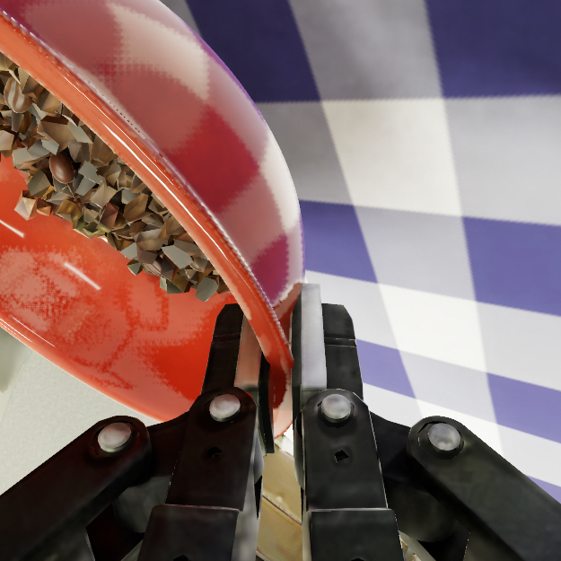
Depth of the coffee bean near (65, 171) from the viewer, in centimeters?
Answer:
about 17.0 cm
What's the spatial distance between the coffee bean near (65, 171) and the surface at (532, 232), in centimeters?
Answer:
about 14.4 cm
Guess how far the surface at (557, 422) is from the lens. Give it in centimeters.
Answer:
about 23.7 cm
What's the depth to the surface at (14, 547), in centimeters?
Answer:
about 8.2 cm
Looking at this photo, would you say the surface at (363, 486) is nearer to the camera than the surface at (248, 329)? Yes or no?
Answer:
yes
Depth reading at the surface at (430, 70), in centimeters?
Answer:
about 14.8 cm
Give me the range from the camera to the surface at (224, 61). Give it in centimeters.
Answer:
about 18.8 cm
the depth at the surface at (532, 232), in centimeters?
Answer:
about 17.0 cm
